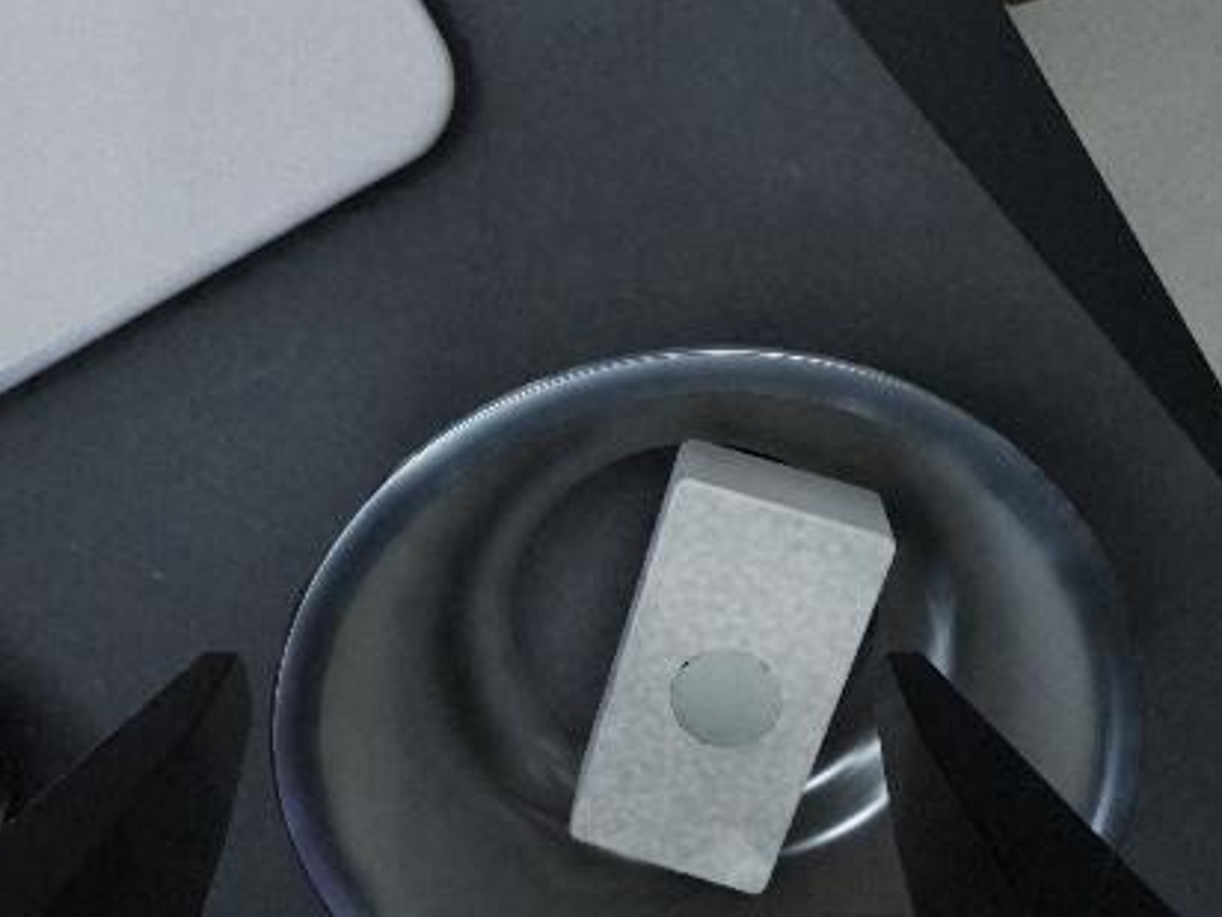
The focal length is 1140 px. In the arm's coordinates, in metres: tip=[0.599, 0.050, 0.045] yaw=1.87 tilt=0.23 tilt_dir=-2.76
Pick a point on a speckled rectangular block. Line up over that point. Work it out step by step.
Speckled rectangular block: at (734, 657)
Where the gripper would land: (588, 468)
Error right in the image ≈ 0.024 m
Error up in the image ≈ -0.023 m
Image right, in the arm's axes = (cos(yaw), sin(yaw)) = (cos(1.87), sin(1.87)) = (-0.295, 0.956)
Image up, in the arm's axes = (-sin(yaw), cos(yaw)) = (-0.956, -0.295)
Move = error right × image right + error up × image up = 0.024 × (-0.295, 0.956) + (-0.023) × (-0.956, -0.295) = (0.015, 0.030) m
Target = tip + move = (0.599, 0.050) + (0.015, 0.030) = (0.614, 0.080) m
Length of the move = √(0.015² + 0.030²) = 0.034 m
Lined up before the move (within 0.02 m)? 0.034 ≥ 0.02, so no
